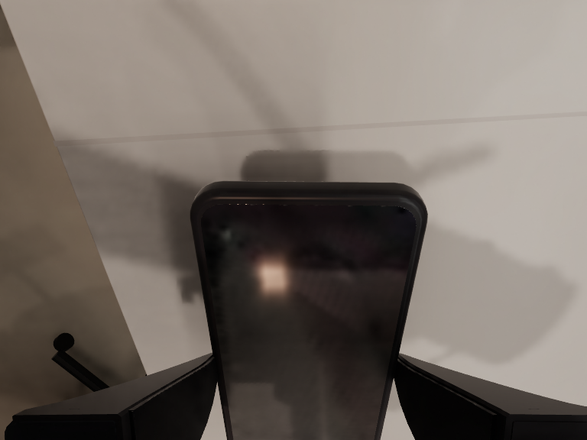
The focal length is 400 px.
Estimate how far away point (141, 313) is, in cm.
23.5
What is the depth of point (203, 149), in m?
0.18
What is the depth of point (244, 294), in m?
0.14
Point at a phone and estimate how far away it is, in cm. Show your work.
Position in the image: (299, 276)
Opposite edges: (205, 310), (407, 310)
Span in the image = 407 - 205 = 202 px
True span ~ 7.4 cm
Depth = focal length * true span / span in the image = 400 * 7.4 / 202 = 14.7 cm
